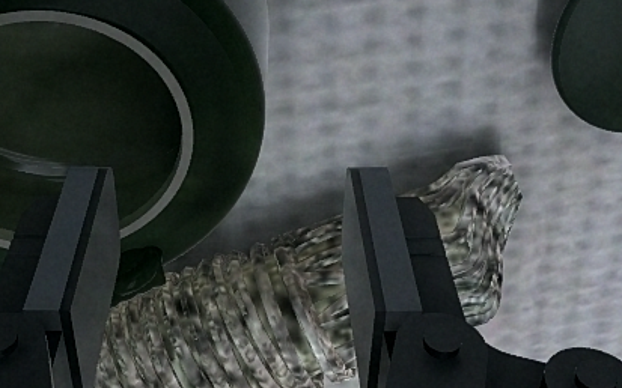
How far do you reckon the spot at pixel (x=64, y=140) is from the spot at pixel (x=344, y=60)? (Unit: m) 0.077 m
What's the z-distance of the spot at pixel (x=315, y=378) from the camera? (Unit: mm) 262 mm
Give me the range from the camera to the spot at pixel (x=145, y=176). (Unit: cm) 23.2 cm
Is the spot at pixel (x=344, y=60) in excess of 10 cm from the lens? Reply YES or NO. YES
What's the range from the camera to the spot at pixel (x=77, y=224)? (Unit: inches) 5.4 in
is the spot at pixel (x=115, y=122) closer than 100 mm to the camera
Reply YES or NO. NO
